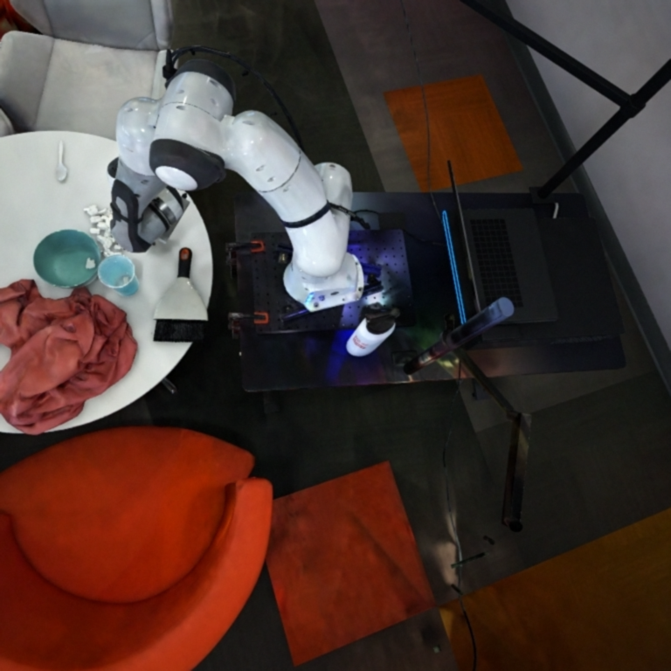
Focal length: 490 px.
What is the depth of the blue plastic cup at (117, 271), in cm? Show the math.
Real size ≈ 12.1 cm
Edges: (101, 261), (138, 285)
Size in pixels = √((138 - 101)² + (285 - 261)²) = 44 px
Distance from the camera = focal length × real size / size in pixels = 490 × 12.1 / 44 = 134.8 cm
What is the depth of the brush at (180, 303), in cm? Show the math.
Real size ≈ 28.2 cm
Edges: (179, 342), (183, 248)
Size in pixels = √((183 - 179)² + (342 - 248)²) = 94 px
Distance from the camera = focal length × real size / size in pixels = 490 × 28.2 / 94 = 147.0 cm
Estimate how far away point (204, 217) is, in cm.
229.4
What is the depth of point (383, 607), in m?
1.98
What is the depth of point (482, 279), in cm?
134.0
